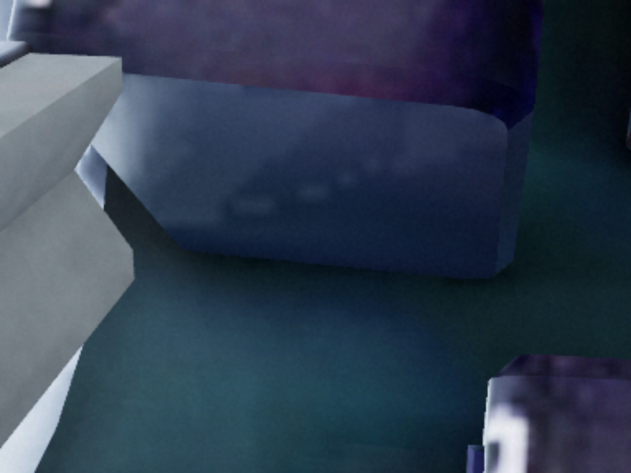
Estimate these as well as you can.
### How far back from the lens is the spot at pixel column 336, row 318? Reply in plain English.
I'd estimate 186 mm.

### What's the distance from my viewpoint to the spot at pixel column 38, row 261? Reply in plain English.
100 mm from the camera.

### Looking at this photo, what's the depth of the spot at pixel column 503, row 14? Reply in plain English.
Around 118 mm.

